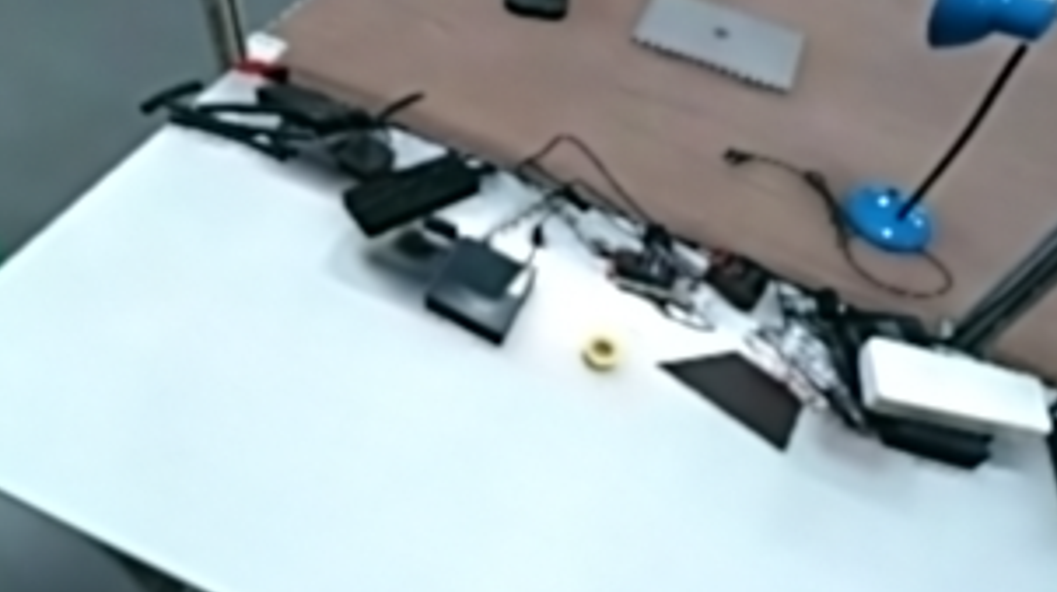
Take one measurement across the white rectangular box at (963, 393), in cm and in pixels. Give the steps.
Actual span: about 22.9 cm
Edge pixels: (861, 372), (1046, 410)
Span in pixels = sqrt((1046 - 861)^2 + (410 - 372)^2) = 189 px
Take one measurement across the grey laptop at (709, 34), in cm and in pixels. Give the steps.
Actual span: about 30.7 cm
Edge pixels: (644, 13), (797, 64)
Span in pixels = sqrt((797 - 644)^2 + (64 - 13)^2) = 161 px
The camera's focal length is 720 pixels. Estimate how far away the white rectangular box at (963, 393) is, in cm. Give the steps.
Depth = focal length * actual span / span in pixels = 720 * 22.9 / 189 = 87.2 cm
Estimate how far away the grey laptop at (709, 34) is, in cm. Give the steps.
Depth = focal length * actual span / span in pixels = 720 * 30.7 / 161 = 137.3 cm
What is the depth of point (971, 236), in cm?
118.6
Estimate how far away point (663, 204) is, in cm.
112.2
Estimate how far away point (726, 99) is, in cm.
129.8
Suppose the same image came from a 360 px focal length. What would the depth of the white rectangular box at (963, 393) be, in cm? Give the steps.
Depth = focal length * actual span / span in pixels = 360 * 22.9 / 189 = 43.6 cm
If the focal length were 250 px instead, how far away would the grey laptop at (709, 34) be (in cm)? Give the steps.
Depth = focal length * actual span / span in pixels = 250 * 30.7 / 161 = 47.7 cm
